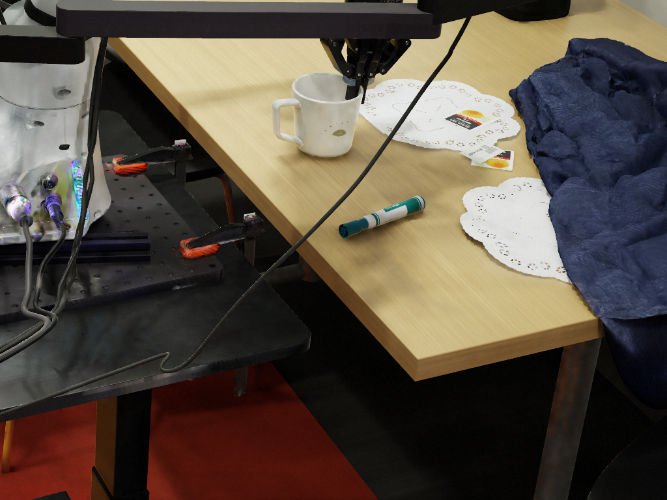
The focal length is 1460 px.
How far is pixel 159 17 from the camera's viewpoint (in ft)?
3.446

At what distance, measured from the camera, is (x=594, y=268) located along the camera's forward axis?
1739 mm

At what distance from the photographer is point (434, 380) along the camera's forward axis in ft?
9.259

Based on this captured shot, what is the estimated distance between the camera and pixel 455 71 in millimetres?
2241

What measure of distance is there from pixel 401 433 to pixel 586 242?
97.4 centimetres

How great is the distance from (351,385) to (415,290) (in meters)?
1.131

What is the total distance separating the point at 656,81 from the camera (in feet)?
7.020

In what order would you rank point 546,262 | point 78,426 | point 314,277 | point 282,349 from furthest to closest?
point 314,277, point 78,426, point 546,262, point 282,349

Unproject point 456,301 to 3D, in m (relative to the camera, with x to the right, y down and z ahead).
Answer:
(0.141, 0.059, 1.661)

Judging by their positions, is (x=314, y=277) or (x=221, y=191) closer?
(x=314, y=277)

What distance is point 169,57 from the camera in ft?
7.203

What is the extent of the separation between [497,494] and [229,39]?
0.915 meters

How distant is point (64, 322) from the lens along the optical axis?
154.2 cm

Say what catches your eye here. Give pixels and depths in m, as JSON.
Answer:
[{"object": "sugar packet", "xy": [478, 151], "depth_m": 1.990}, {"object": "marker", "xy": [413, 204], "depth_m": 1.819}, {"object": "white cup", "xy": [330, 120], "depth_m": 1.905}, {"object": "white doily", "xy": [494, 207], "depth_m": 1.863}]

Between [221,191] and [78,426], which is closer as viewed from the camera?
[78,426]

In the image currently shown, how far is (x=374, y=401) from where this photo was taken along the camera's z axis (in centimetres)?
274.5

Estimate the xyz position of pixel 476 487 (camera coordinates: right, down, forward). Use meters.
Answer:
(0.250, 0.415, 2.548)

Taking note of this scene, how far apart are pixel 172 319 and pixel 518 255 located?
44.5cm
